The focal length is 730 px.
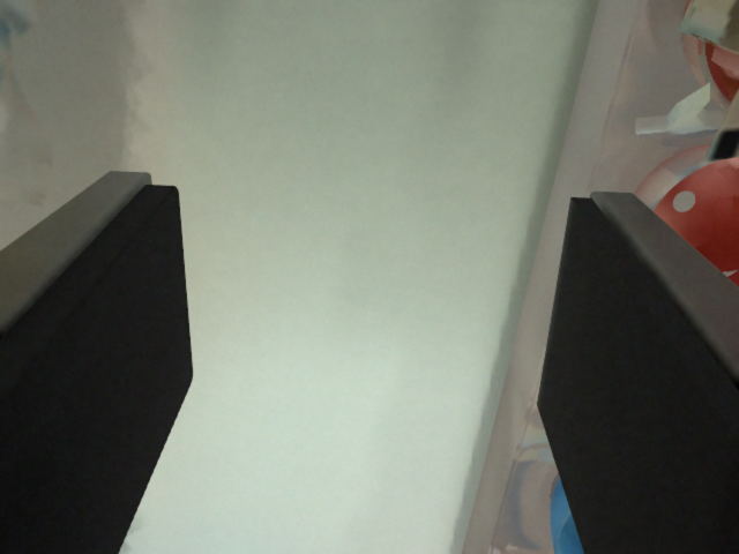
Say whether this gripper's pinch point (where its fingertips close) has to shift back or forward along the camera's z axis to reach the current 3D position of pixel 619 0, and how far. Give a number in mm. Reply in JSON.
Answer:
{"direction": "forward", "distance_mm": 42}

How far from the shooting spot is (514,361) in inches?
6.20

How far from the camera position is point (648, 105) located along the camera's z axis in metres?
0.12

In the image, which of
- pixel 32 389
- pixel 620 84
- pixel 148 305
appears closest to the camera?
pixel 32 389

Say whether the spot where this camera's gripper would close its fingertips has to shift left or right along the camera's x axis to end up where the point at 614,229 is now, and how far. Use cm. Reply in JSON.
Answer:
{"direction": "right", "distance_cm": 2.1}

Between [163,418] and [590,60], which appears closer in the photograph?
[163,418]

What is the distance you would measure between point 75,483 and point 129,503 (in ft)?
0.04

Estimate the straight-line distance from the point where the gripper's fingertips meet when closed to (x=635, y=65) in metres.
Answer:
0.07

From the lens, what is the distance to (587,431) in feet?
0.20

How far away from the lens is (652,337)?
0.05 metres

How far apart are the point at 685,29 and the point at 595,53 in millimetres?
32

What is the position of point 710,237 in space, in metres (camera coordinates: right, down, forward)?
(0.062, -0.007, 0.133)

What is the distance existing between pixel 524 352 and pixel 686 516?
0.357ft

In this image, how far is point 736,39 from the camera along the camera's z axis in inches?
3.79

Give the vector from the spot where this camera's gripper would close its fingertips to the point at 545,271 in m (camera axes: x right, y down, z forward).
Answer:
(0.035, -0.003, 0.066)

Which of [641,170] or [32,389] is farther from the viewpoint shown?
[641,170]

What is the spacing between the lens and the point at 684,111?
0.338 feet

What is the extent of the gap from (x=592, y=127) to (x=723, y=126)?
2.5 centimetres

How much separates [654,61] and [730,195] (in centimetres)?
3.2

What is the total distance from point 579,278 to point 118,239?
40mm

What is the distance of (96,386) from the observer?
5.2cm

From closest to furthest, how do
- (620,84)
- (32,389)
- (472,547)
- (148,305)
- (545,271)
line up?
(32,389)
(148,305)
(620,84)
(545,271)
(472,547)

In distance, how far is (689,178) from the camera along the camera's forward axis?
0.426 ft

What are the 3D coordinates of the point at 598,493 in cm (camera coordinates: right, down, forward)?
(1.8, 1.7, 5.8)

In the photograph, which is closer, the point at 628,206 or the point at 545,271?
the point at 628,206

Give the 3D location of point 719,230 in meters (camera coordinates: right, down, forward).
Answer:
(0.063, -0.008, 0.132)

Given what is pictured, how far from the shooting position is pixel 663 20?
111mm
